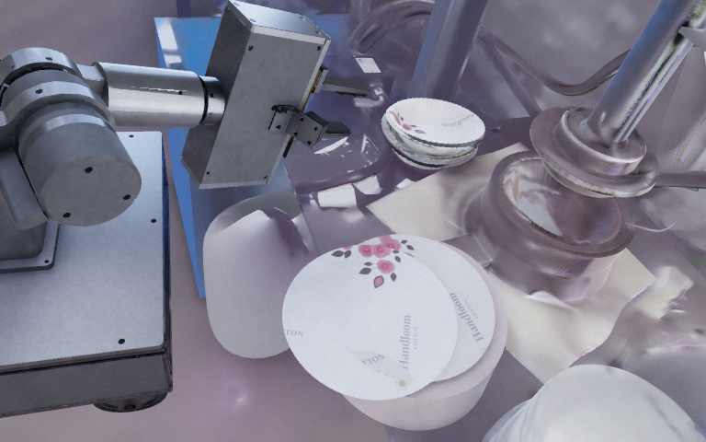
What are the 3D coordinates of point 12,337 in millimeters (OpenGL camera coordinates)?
(-504, -172, -765)

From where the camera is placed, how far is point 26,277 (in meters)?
0.832

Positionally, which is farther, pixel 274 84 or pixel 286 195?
pixel 286 195

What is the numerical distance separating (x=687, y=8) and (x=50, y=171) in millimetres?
558

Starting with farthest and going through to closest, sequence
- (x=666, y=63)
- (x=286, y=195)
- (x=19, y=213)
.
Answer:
1. (x=286, y=195)
2. (x=666, y=63)
3. (x=19, y=213)

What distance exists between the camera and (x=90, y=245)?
89.3cm

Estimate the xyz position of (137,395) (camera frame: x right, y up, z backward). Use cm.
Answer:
(-37.6, -30.4, -90.3)

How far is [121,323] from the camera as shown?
31.82 inches

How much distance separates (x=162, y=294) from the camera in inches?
33.64

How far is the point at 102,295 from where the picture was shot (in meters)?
0.835

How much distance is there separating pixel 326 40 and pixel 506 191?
0.361 m

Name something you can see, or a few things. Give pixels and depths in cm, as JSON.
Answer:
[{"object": "press ram", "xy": [617, 168], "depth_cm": 60.0}, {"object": "white paper disc", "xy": [422, 334], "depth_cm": 56.8}]

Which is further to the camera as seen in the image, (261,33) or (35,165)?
(261,33)

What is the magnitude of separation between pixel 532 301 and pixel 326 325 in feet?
0.986

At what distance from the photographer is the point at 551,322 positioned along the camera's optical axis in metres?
0.675

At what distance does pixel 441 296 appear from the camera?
1.975 ft

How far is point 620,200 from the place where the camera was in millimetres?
733

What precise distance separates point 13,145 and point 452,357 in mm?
439
